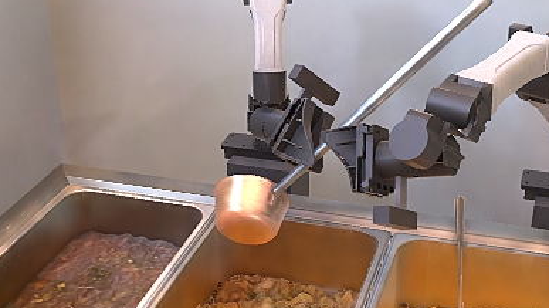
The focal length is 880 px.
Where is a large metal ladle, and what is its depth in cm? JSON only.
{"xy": [263, 216], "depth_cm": 137.3}
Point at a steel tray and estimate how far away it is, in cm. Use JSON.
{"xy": [64, 207], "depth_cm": 176.4}
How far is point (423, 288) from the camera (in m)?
1.594
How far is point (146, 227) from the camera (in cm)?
176.3
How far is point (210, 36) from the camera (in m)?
2.108
